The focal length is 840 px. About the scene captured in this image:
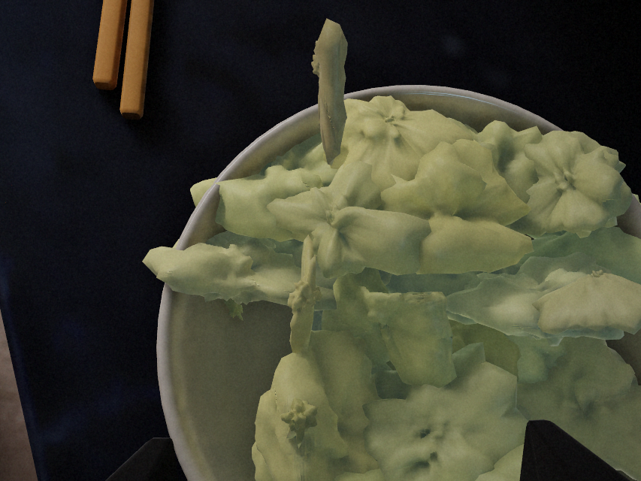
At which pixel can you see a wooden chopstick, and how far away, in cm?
(101, 77), 25.3 cm

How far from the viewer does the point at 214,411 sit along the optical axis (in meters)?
0.213

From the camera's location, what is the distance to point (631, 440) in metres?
0.205

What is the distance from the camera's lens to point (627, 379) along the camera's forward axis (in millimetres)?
210

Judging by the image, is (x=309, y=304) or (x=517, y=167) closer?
(x=309, y=304)

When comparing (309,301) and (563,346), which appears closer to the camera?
(309,301)

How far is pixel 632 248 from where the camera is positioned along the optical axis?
0.212 metres

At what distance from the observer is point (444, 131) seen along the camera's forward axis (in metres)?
0.200

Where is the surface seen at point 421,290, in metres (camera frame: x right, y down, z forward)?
(0.024, 0.012, 0.200)

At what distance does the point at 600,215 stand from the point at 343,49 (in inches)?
3.80

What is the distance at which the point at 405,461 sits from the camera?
0.183m

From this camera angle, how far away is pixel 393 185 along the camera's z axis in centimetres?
19.1

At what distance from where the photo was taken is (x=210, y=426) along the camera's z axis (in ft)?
0.685

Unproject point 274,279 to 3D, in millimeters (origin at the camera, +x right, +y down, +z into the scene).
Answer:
(-11, 9, 196)

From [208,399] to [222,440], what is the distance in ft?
0.036

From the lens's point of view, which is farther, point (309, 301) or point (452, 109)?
point (452, 109)

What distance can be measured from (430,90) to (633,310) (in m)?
0.076

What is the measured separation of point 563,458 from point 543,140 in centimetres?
12.6
